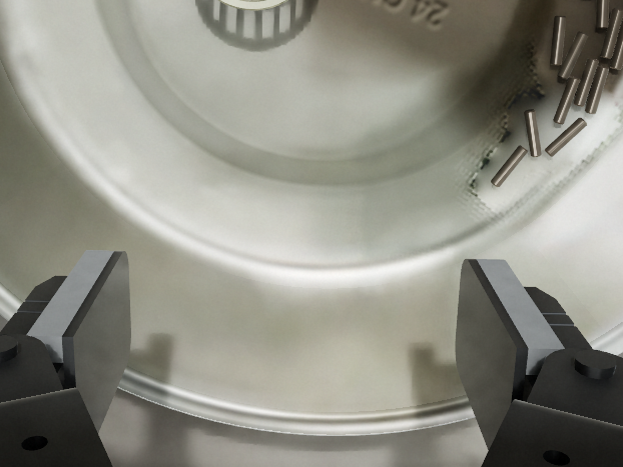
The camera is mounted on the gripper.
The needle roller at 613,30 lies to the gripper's right.
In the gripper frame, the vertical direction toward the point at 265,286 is down.
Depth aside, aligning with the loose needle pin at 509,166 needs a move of 6.0 cm right and 0.3 cm up.
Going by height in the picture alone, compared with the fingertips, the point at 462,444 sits lower.
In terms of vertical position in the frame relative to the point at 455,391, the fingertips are further up.
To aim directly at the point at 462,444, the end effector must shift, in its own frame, down.
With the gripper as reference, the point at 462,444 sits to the right.
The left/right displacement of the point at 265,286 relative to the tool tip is 0.8 cm left.
